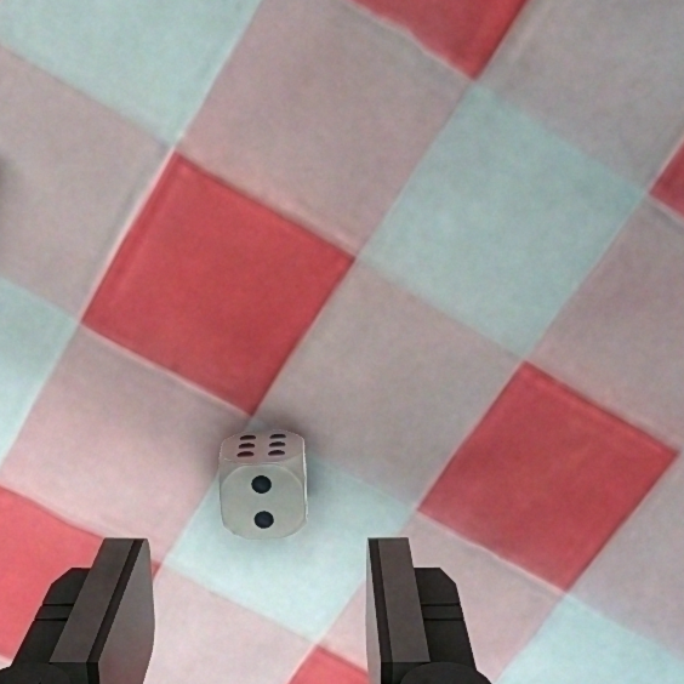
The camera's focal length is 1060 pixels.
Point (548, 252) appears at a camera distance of 21.2 cm.
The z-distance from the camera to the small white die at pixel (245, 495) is 20.9 cm.
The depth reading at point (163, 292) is 21.1 cm.
